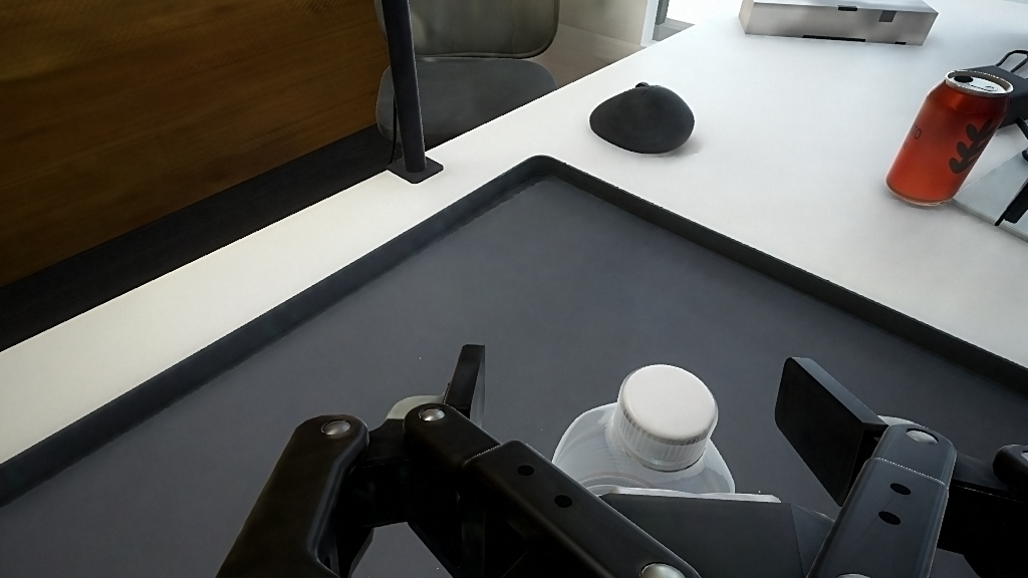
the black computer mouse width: 82 millimeters.
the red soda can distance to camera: 497 millimeters.
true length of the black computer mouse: 120 millimeters.
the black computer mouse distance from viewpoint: 632 millimeters.
